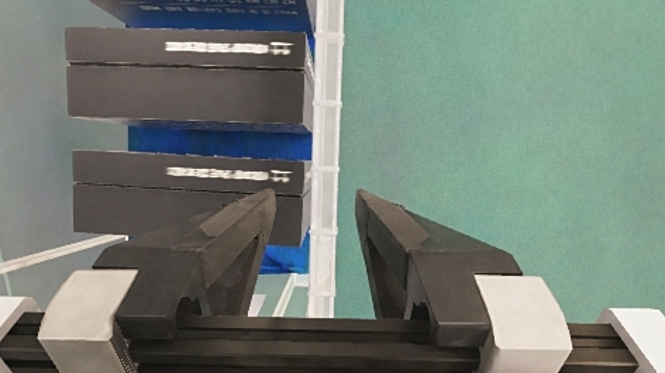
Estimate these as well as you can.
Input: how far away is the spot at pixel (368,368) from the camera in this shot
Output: ~79 millimeters
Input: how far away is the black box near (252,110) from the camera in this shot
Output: ~226 millimeters
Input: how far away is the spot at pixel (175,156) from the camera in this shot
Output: ~229 millimeters
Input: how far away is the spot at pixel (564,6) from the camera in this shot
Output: ~331 millimeters
